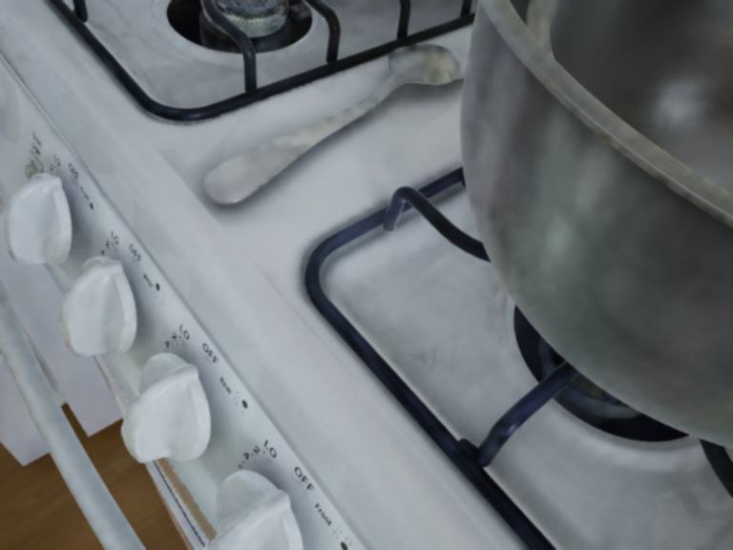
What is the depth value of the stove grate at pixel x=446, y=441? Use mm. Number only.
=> 216
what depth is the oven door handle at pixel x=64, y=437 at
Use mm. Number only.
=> 351
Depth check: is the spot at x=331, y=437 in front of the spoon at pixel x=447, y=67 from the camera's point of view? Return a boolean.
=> True
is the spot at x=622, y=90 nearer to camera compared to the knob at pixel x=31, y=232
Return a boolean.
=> True
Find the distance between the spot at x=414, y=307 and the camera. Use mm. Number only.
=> 283
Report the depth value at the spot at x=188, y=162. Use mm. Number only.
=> 290
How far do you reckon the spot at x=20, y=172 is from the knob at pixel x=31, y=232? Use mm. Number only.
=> 85
